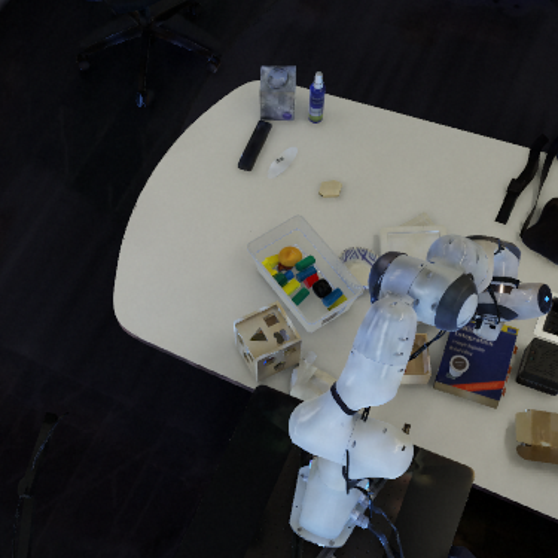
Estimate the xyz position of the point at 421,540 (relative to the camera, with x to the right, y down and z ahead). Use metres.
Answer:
(0.347, 0.633, 1.776)

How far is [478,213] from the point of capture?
2470mm

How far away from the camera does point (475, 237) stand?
1.65 metres

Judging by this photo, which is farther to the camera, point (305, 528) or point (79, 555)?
point (79, 555)

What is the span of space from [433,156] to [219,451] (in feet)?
4.24

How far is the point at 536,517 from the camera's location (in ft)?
7.34

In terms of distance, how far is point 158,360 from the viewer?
3.01 meters

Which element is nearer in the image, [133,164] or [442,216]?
[442,216]

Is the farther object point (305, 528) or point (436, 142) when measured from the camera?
point (436, 142)

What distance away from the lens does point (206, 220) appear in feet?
8.02

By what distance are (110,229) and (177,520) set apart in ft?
4.37

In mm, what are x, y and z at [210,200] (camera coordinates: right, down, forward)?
(-224, -247, 2488)

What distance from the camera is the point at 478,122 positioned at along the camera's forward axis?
367.0 cm

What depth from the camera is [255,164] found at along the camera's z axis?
8.416 ft

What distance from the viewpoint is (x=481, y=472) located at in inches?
79.55

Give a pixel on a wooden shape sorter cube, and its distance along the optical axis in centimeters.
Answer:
(261, 326), 210.1 centimeters

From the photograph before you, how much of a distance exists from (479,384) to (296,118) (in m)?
1.12

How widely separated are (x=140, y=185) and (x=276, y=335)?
4.949ft
